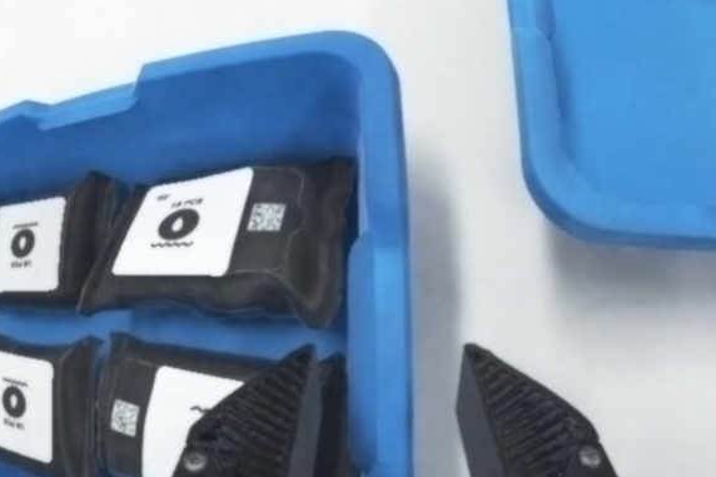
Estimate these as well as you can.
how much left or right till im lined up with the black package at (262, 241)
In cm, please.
Left by 5.1cm
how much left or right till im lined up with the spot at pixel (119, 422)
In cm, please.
Left by 11.4cm
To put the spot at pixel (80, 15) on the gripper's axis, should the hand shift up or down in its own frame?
Up
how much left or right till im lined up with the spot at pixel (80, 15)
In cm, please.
Left by 28.5cm
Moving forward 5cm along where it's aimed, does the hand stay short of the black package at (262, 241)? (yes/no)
Yes
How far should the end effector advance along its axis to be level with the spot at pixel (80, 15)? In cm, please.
Roughly 28.4cm
